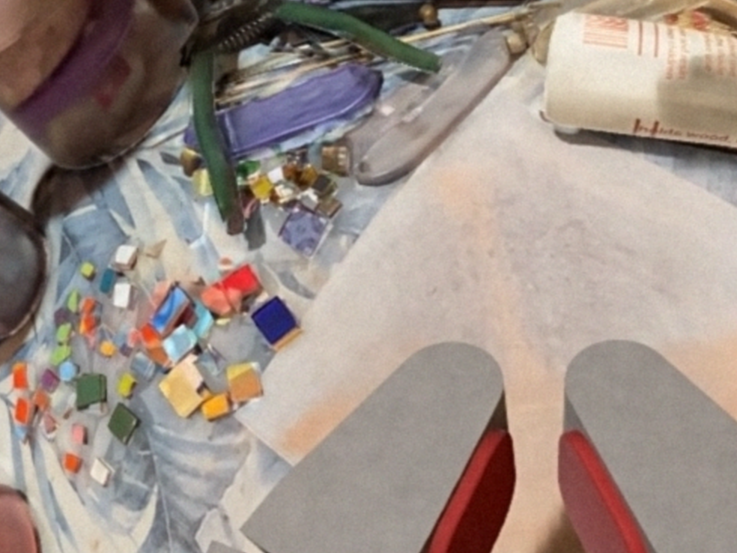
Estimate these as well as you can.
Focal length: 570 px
> Can you see whether the point at 608,516 or the white glue bottle at pixel 597,50 is farther from the camera?
white glue bottle at pixel 597,50
> How long would a straight line from the white glue bottle at pixel 597,50 to the point at 74,69 be in inches? Number only.
12.4
> The point at 659,341 — depth in inches? Number only.
9.7
